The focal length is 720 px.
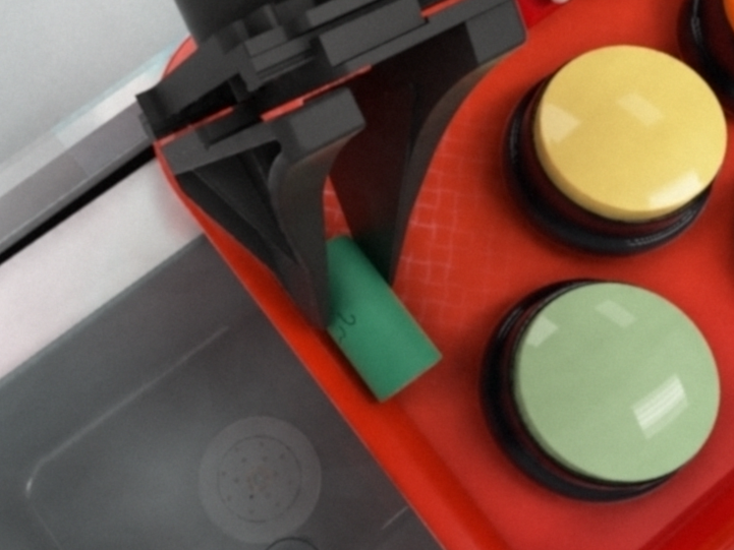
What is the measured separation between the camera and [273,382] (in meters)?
0.368

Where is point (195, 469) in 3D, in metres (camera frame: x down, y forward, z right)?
(0.097, 0.351, -0.085)

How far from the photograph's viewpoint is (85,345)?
0.300 meters

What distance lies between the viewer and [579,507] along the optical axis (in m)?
0.278

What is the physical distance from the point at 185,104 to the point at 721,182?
23.0 centimetres

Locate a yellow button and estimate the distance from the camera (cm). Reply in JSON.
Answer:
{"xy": [619, 118], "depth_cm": 27.8}

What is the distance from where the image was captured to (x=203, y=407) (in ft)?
1.185

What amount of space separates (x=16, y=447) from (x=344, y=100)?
0.253 meters

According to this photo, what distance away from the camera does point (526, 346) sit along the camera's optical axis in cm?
25.9

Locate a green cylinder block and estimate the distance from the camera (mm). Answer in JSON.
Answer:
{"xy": [385, 363], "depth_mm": 260}

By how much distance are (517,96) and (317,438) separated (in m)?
0.189

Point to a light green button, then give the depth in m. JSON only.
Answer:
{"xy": [615, 387], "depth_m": 0.251}

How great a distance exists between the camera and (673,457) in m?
0.249

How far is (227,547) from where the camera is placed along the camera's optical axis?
0.342 meters

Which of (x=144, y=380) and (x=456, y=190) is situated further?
(x=144, y=380)

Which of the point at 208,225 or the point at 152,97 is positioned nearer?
the point at 152,97

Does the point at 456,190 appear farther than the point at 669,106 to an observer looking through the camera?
Yes

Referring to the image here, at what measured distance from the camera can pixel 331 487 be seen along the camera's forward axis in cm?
35.5

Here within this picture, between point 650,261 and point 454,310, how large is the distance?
0.277 ft

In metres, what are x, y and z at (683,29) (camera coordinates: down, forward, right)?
(-0.106, 0.326, 0.137)
